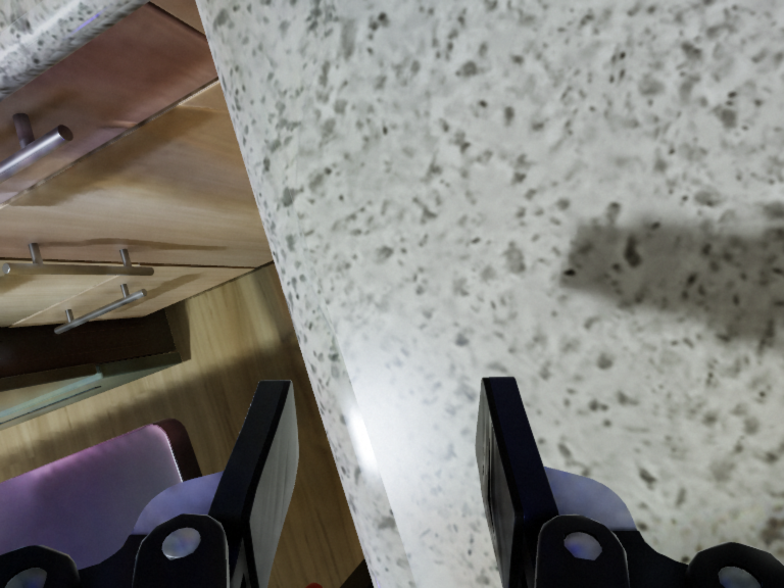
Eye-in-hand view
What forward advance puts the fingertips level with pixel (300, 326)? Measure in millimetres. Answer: 111 mm
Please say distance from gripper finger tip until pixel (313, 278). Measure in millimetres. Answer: 122 mm
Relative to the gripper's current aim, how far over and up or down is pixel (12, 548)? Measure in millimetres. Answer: Left: 276 mm; down: 279 mm
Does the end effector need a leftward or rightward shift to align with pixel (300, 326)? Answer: Left
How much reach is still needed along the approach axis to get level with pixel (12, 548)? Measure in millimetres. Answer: 193 mm
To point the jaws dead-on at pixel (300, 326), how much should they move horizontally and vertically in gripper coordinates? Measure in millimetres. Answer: Left: 37 mm; down: 43 mm
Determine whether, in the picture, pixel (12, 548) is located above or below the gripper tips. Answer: Below
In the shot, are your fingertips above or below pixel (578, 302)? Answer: Below
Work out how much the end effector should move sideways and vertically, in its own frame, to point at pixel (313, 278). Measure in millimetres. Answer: Left: 31 mm; down: 23 mm
